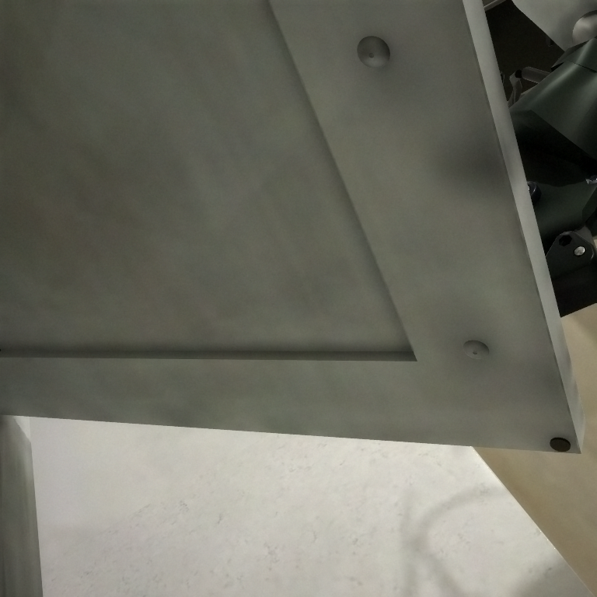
I need the actual distance from the spot at [573, 487] to the spot at [324, 33], not the on-screen one.

1.975m.

Estimate the true distance between the spot at [343, 297] and the spot at [235, 242].

0.050m.

How far is the spot at [533, 495] to the spot at [577, 563]?

0.221m.

Taking 3m as the threshold, is the spot at [533, 495] beyond it from the camera? Reply YES or NO.

NO.

Tell me the distance between the camera and the spot at [235, 242].

0.322m.

Tell me: the spot at [573, 487] or the spot at [324, 33], which is nearer the camera?

The spot at [324, 33].

